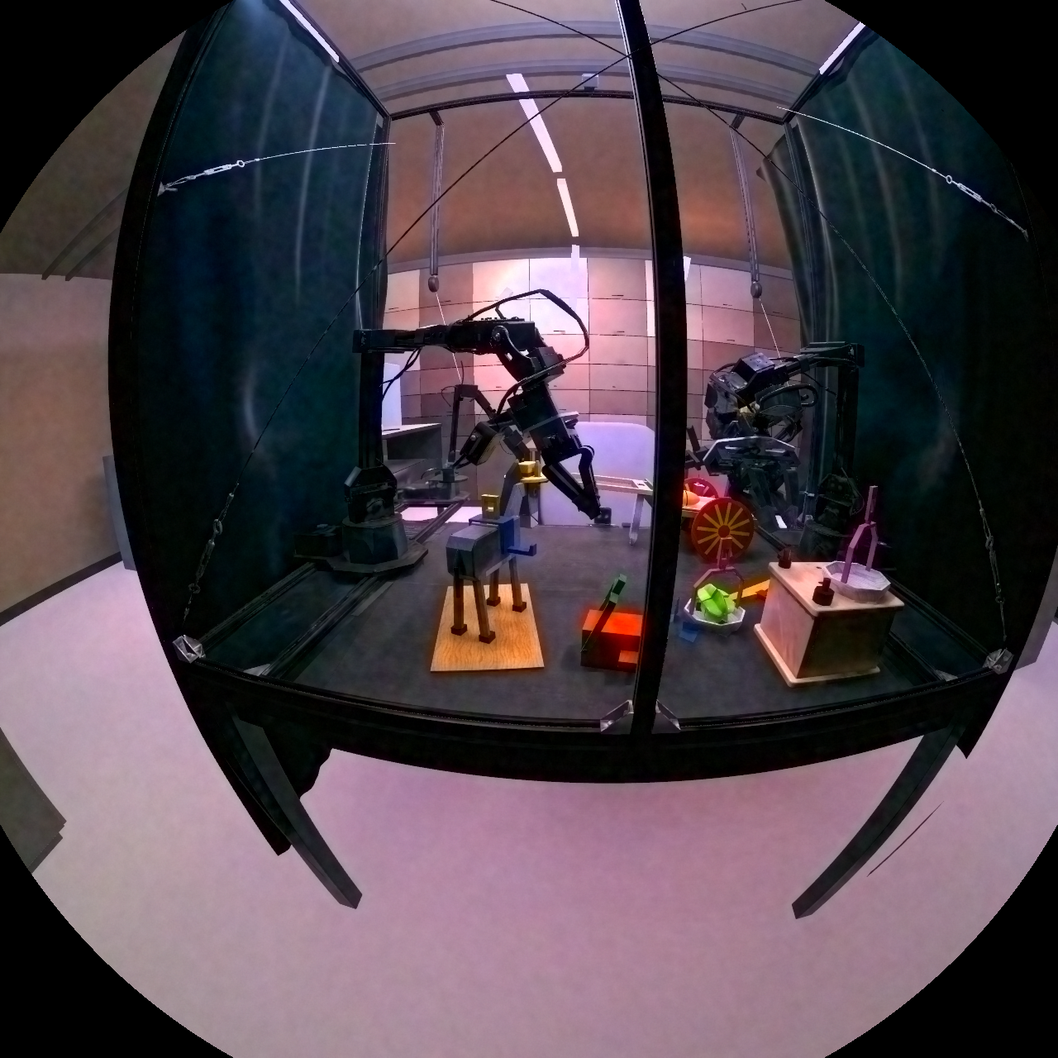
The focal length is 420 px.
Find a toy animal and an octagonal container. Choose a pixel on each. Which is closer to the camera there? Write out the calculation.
Toy animal: at (476, 543), depth ≈ 50.5 cm
Octagonal container: at (871, 589), depth ≈ 37.2 cm
Compare the depths: 37.2 < 50.5
Answer: octagonal container
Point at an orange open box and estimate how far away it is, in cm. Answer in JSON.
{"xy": [606, 637], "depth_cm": 47.5}
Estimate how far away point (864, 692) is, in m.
0.375
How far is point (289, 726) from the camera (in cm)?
44.9
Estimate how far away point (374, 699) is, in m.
0.402
